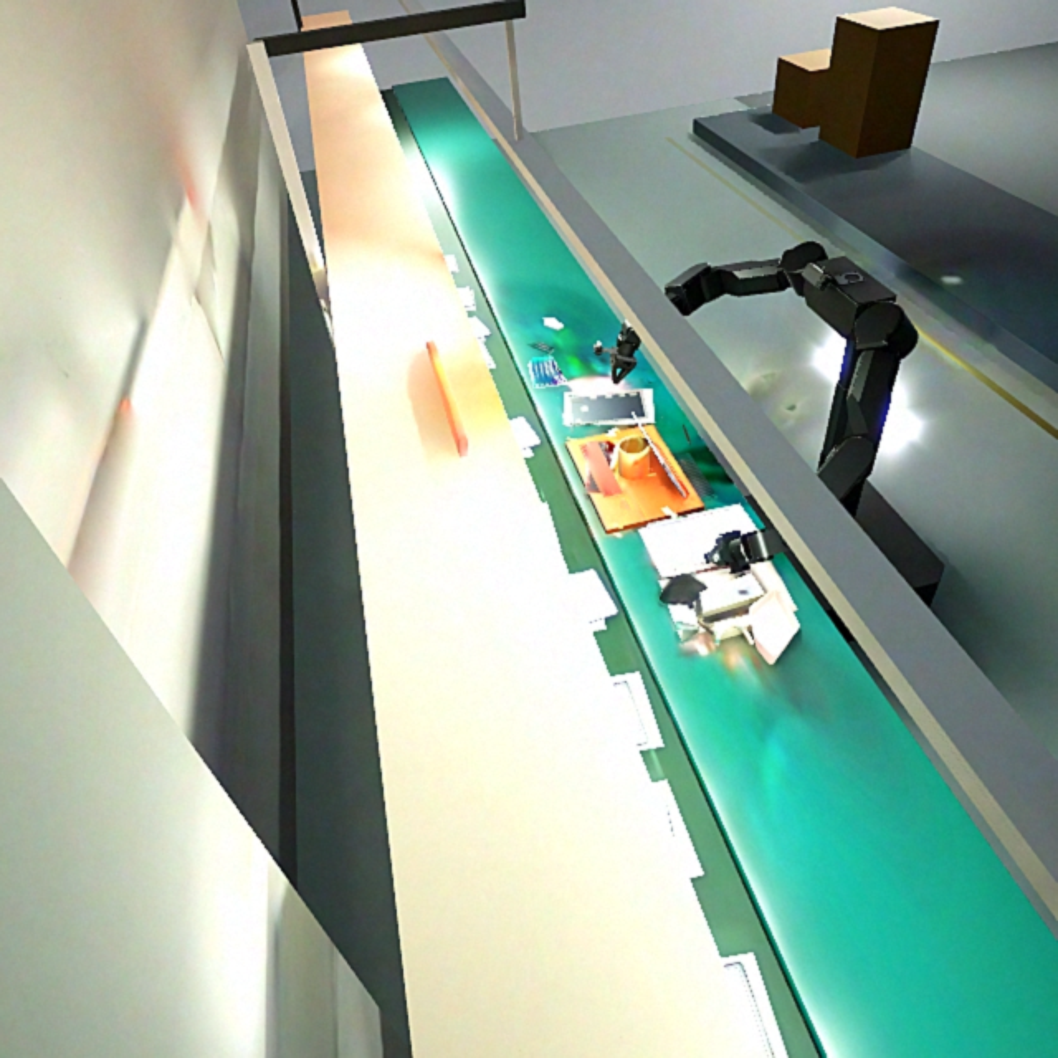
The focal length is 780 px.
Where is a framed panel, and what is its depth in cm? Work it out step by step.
Location: (612, 405)
Edge pixels: (568, 410), (646, 403)
Apparent span = √((646 - 568)² + (410 - 403)²) = 78 px
Actual span ≈ 25.9 cm
Distance from the camera = focal length · actual span / apparent span = 780 · 25.9 / 78 = 259.0 cm
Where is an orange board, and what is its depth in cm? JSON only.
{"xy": [650, 493], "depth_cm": 224.0}
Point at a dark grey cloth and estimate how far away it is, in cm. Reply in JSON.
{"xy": [686, 592], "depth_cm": 195.3}
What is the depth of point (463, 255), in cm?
366.3
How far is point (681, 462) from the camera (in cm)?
235.0
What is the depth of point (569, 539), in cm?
218.3
